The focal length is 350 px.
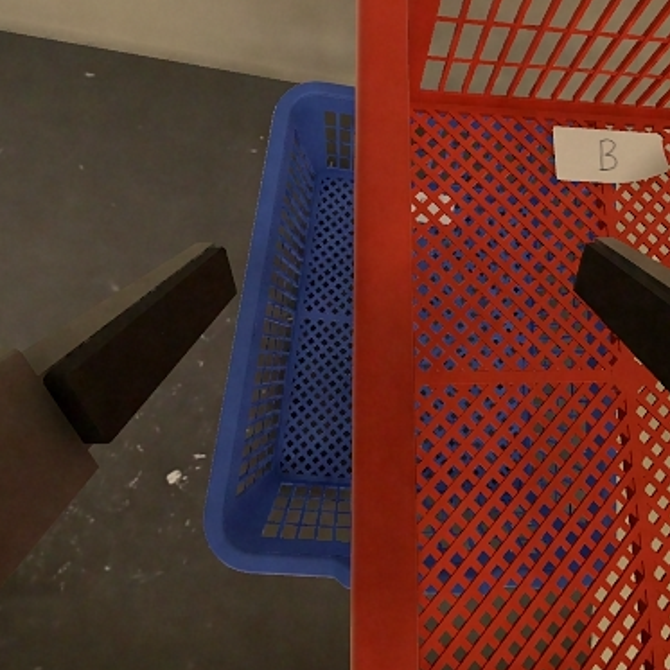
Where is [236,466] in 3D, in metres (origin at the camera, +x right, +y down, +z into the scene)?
(-0.056, 0.081, 0.249)

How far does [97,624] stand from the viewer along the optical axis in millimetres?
343

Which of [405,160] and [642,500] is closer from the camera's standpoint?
[405,160]

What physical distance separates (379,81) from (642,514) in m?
0.21

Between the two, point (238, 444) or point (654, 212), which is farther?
point (238, 444)

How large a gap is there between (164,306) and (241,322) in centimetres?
18.4

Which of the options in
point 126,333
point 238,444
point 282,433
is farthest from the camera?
point 282,433

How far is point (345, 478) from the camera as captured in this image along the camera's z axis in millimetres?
322

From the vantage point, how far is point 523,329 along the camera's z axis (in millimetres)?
158

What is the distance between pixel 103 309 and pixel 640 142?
0.24 m

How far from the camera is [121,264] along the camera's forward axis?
1.178 feet

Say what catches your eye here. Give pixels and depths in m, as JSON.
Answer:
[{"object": "blue basket", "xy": [238, 534], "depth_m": 0.249}]

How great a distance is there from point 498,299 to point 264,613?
328mm

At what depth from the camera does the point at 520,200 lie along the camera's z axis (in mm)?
161

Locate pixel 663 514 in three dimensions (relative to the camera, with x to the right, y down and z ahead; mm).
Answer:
(158, 84, 149)

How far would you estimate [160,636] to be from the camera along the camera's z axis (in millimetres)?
338

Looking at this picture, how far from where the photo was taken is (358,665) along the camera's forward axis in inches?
2.92

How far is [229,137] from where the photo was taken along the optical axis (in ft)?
1.17
